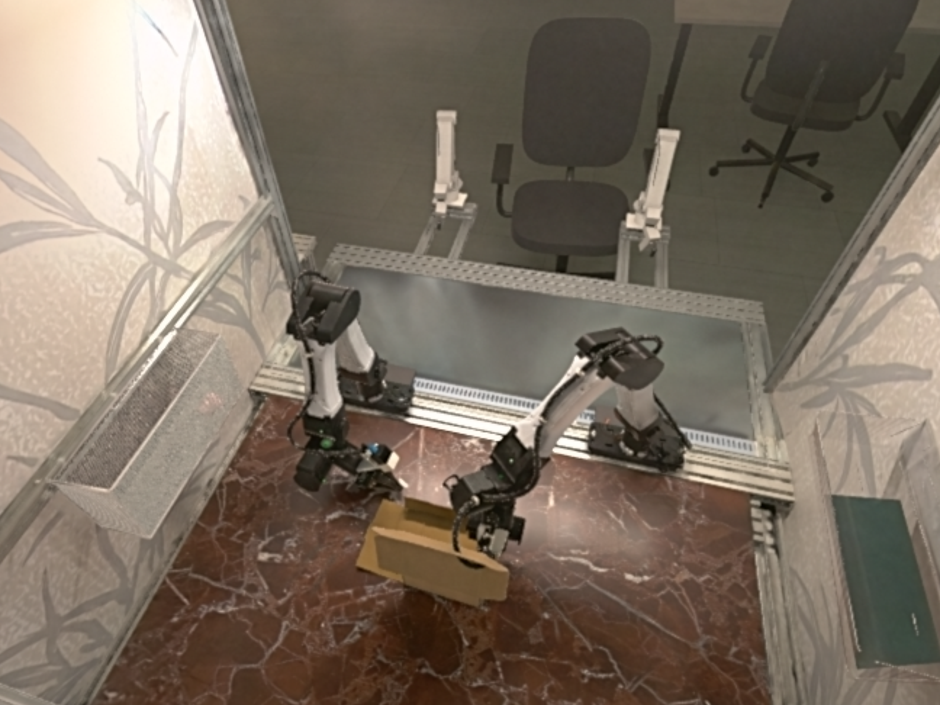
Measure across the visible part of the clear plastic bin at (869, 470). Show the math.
Real span ≈ 36.8 cm
Edges: (838, 412), (931, 684)
Span in pixels = √((931 - 838)² + (684 - 412)²) = 287 px
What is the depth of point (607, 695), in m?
0.94
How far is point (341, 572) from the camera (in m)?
1.10
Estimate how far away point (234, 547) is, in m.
1.15
